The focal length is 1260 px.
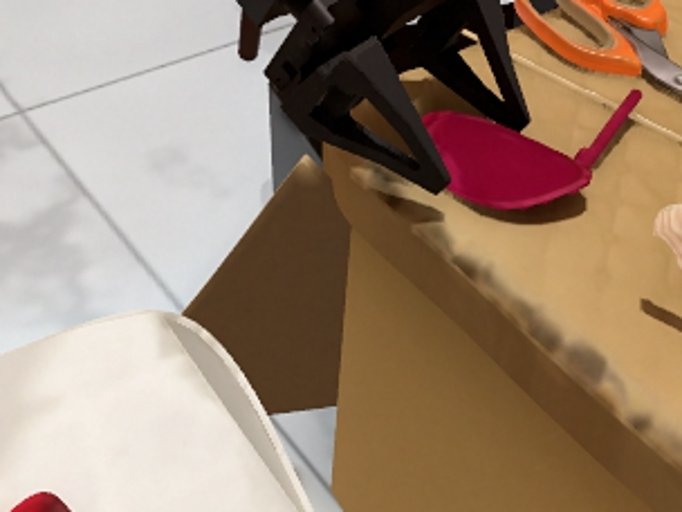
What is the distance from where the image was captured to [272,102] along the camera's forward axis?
1.609 m

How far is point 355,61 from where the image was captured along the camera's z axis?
0.565 m

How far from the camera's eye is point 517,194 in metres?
0.600

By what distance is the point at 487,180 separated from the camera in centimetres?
61.2

